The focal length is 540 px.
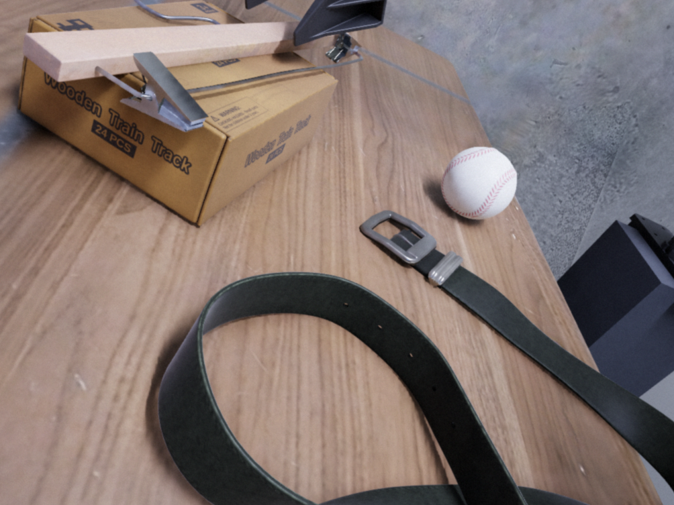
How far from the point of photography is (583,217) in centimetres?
129.5

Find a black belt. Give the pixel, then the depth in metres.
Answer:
[216, 466], 0.205 metres

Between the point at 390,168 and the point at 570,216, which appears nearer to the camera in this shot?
the point at 390,168

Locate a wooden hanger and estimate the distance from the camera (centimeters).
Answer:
(54, 55), 26.9 centimeters

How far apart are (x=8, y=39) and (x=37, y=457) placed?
349 millimetres

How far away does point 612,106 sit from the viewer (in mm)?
1125

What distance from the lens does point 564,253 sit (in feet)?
4.470

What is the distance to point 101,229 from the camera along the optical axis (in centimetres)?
30.9

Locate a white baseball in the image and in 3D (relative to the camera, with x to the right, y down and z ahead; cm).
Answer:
[474,175], at (12.7, -7.1, 49.7)

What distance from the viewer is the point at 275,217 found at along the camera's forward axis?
39.6 cm

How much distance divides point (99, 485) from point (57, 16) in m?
0.281

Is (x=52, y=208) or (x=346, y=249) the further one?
(x=346, y=249)

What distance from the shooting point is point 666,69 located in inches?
42.36

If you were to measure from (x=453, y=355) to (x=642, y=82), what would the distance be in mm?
995

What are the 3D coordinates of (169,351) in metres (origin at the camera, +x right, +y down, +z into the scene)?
(-0.084, 0.049, 0.269)

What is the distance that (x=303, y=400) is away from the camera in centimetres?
28.3

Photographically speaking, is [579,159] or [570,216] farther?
[570,216]

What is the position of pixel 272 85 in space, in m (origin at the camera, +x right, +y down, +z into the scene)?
(-0.048, -0.125, 0.399)

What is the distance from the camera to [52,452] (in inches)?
8.27

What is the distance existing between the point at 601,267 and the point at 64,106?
708 mm
